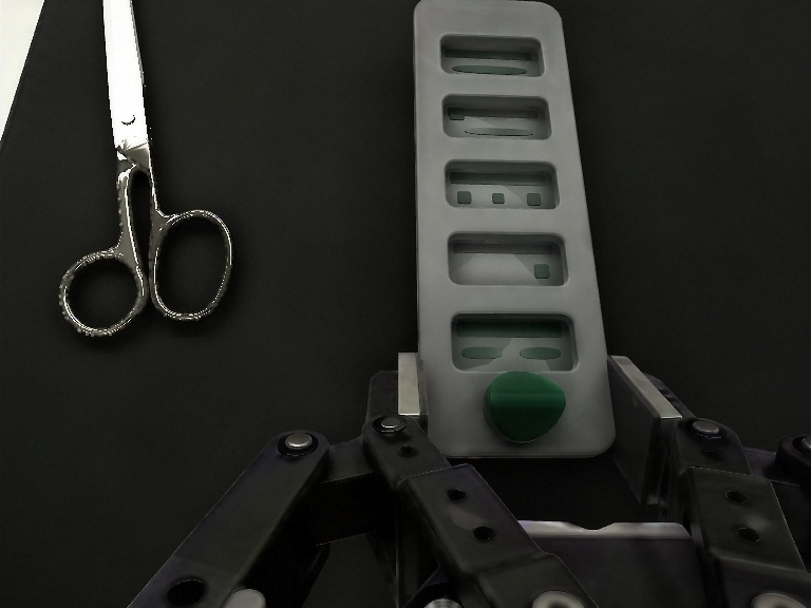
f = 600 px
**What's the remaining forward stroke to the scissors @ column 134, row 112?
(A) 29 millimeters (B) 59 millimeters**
(B) 59 millimeters

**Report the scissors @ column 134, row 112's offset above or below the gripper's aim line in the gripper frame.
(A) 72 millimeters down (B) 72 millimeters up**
(B) 72 millimeters up

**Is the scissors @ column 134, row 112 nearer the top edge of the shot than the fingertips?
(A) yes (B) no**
(A) yes

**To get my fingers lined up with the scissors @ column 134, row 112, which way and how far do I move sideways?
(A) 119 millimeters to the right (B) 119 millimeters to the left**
(B) 119 millimeters to the left

